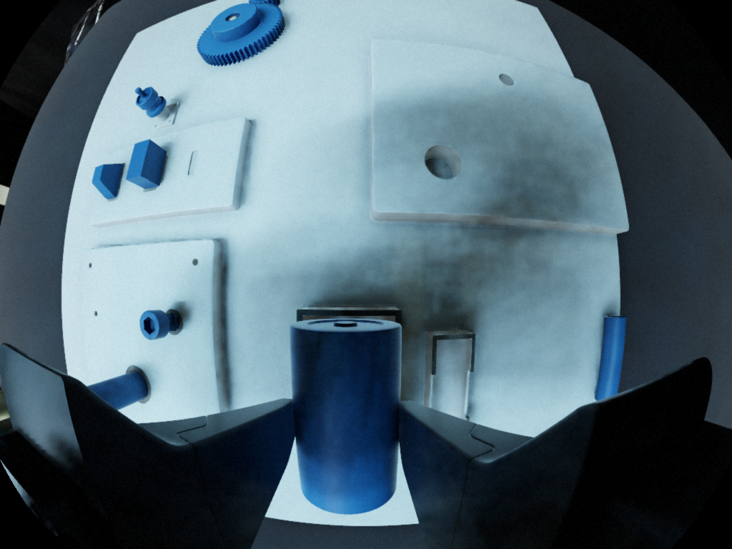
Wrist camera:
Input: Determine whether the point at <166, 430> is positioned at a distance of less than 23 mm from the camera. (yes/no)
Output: No.
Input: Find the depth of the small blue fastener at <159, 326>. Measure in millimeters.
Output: The camera is 95 mm from the small blue fastener at <159, 326>.
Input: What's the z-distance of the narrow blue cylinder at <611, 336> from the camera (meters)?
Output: About 0.111 m.
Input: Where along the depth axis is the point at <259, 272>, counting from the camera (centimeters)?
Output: The depth is 12.4 cm.
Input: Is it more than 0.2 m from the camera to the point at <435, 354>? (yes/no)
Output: No.
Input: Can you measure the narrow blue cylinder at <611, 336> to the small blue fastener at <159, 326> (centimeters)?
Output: They're about 22.2 cm apart.
